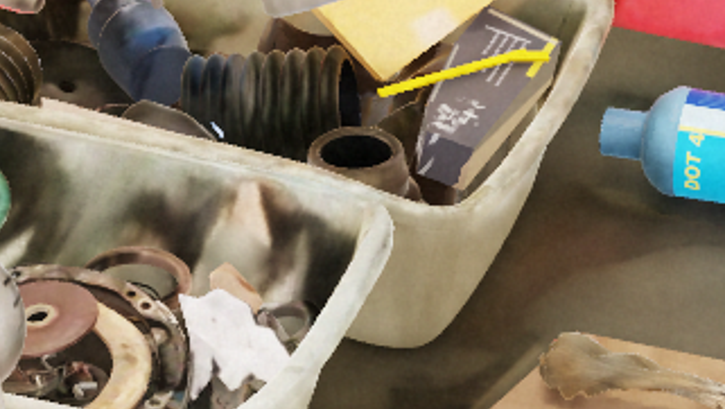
the jagged white scrap at (231,353) range from camera (meters): 4.26
distance from camera to the spot at (147,1) (meters): 4.65
sensor-to-spot at (705,274) distance (meters): 4.54
